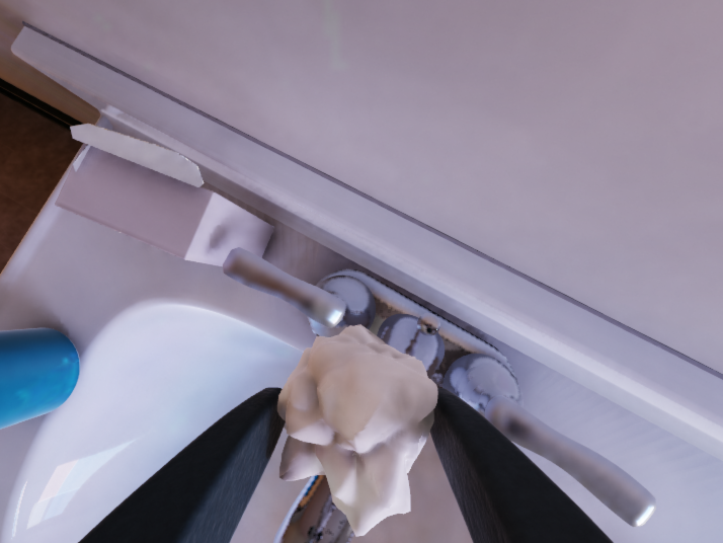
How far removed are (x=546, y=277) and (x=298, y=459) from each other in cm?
12.7

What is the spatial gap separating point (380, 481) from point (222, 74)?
0.491 ft

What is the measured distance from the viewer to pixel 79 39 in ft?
0.588

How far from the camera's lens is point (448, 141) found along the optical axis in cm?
8.8

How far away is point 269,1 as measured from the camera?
0.238 ft

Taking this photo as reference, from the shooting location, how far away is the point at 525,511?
0.065m

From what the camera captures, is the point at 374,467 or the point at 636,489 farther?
the point at 636,489

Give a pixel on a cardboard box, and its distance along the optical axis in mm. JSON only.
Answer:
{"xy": [105, 190], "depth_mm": 173}

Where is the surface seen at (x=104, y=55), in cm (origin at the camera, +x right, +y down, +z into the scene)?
(-14.6, -12.3, 18.3)

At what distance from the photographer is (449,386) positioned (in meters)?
0.196

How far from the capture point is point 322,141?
0.135 metres

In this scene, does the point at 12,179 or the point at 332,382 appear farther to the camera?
the point at 12,179

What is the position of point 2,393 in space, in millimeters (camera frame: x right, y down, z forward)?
(-217, 73, 202)

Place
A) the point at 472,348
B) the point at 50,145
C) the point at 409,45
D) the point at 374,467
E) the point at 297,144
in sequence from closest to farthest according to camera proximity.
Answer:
the point at 409,45, the point at 374,467, the point at 297,144, the point at 472,348, the point at 50,145

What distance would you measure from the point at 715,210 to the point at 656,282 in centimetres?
4.7

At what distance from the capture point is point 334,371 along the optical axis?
0.094 meters

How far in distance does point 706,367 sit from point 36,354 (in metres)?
0.387

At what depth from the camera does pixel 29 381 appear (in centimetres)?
21.7
